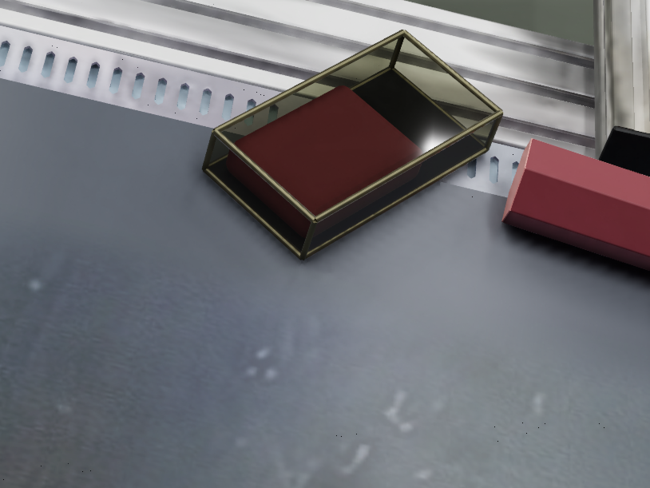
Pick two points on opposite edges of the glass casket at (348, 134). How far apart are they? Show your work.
Real size ≈ 7.4 cm
Edge pixels: (313, 75), (392, 208)
Size in pixels = √((392 - 313)² + (208 - 75)²) = 155 px
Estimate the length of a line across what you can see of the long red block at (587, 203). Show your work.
Real size ≈ 4.2 cm
Edge pixels: (574, 245), (602, 161)
Size in pixels = √((602 - 574)² + (245 - 161)²) = 89 px
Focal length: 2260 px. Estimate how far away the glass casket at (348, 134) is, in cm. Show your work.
Depth = focal length · real size / size in pixels = 2260 · 7.4 / 155 = 107.9 cm
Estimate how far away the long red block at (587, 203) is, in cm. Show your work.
Depth = focal length · real size / size in pixels = 2260 · 4.2 / 89 = 106.7 cm
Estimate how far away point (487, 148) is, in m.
1.10
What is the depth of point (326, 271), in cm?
102.4
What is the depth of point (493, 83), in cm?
115.2
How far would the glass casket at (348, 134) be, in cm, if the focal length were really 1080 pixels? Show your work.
Depth = focal length · real size / size in pixels = 1080 · 7.4 / 155 = 51.6 cm
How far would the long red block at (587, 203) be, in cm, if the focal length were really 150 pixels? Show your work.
Depth = focal length · real size / size in pixels = 150 · 4.2 / 89 = 7.1 cm
